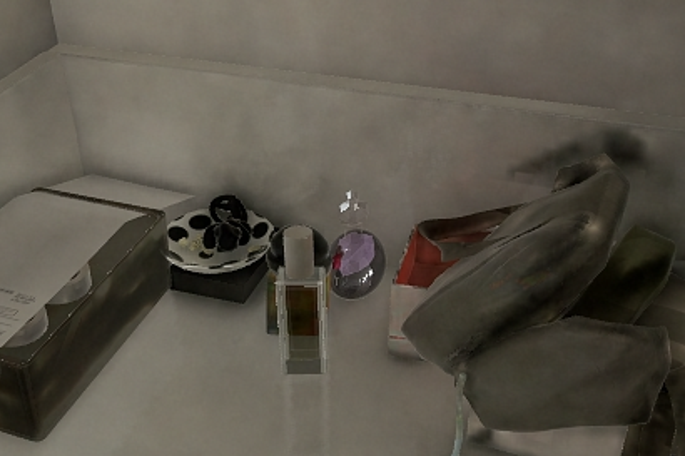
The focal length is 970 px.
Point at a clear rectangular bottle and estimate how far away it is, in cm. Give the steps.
Location: (299, 341)
Endpoints: (277, 321), (327, 319)
Size in pixels = √((327 - 277)² + (321 - 319)²) = 50 px
Physical size ≈ 3.5 cm
Depth = focal length × physical size / size in pixels = 970 × 3.5 / 50 = 67.9 cm
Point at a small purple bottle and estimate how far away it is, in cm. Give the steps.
Location: (348, 261)
Endpoints: (357, 190), (357, 298)
Size in pixels = 298 - 190 = 108 px
Physical size ≈ 8.4 cm
Depth = focal length × physical size / size in pixels = 970 × 8.4 / 108 = 75.4 cm
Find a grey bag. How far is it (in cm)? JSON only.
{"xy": [555, 380], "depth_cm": 53.8}
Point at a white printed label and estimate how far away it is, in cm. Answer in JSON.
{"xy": [27, 271], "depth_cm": 69.9}
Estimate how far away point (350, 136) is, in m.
0.757
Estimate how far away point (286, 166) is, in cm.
79.8
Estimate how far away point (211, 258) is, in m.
0.798
